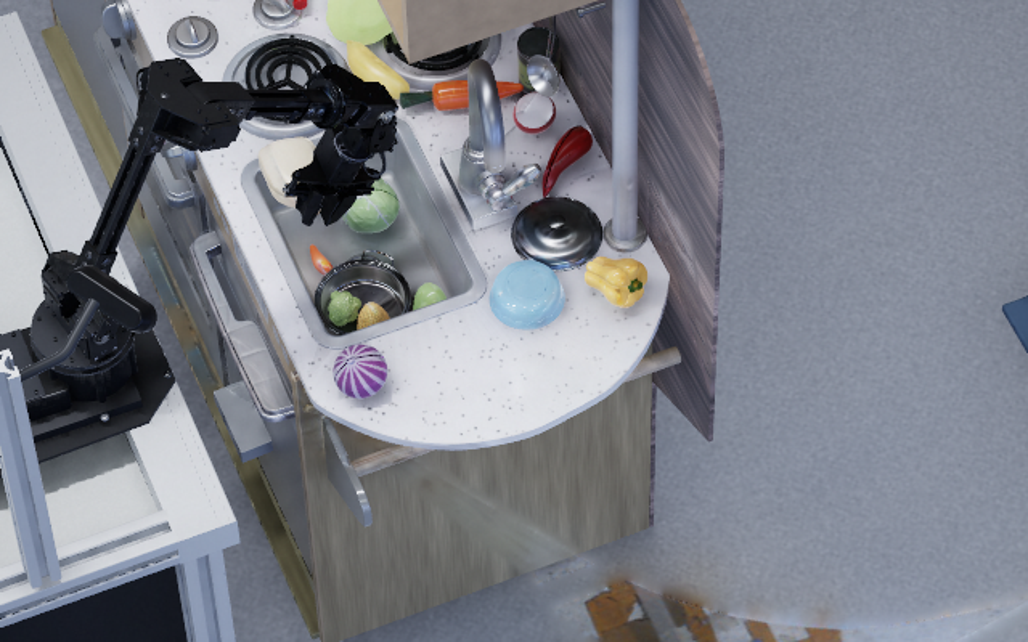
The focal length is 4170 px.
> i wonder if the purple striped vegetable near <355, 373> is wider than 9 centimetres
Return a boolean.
false
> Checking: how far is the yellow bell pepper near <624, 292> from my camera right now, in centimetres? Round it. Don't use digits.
four hundred twenty-three centimetres
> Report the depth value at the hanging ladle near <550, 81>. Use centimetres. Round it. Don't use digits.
four hundred thirty-five centimetres
